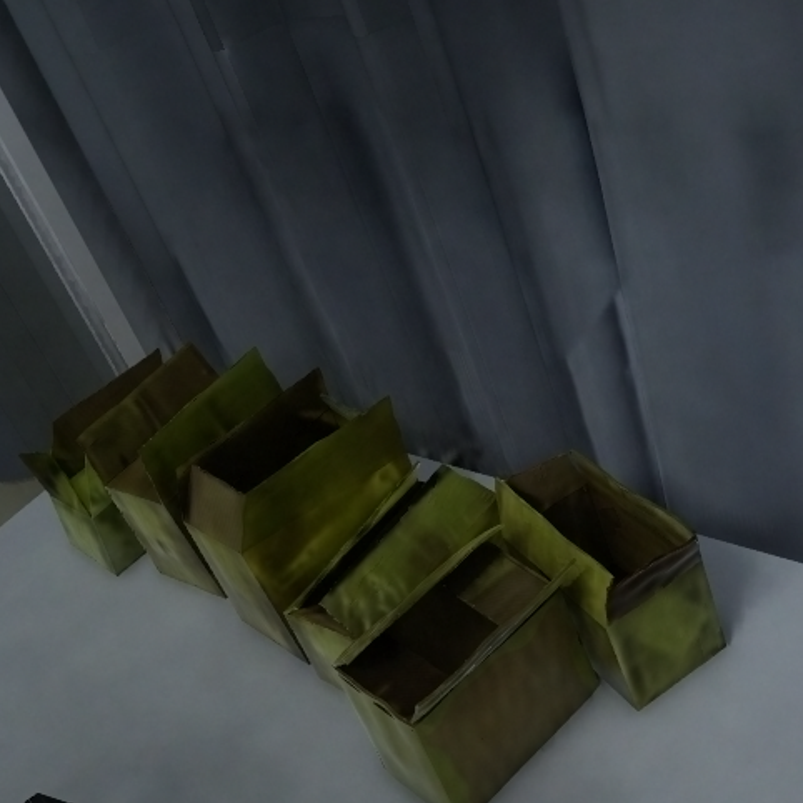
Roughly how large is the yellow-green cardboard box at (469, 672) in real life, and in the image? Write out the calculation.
Real size ≈ 18.7 cm
Endpoints: (381, 761), (568, 574)
Apparent size = √((568 − 381)² + (761 − 574)²) = 264 px
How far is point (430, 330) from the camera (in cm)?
115.2
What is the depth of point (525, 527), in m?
0.852
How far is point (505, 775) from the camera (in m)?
0.824
